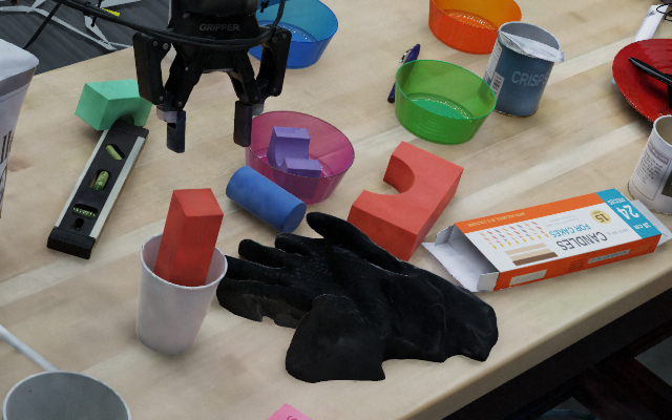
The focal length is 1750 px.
Between the blue cylinder block near column 269, row 204 and the green bowl near column 432, row 87, the greater distance from the camera belongs to the green bowl.
The distance separating the white cup near column 170, row 312 and the green block near column 93, row 102 is roughly 1.1 ft.
From the black glove near column 331, row 291 to the green bowl near column 432, row 87 it is 1.5 ft.
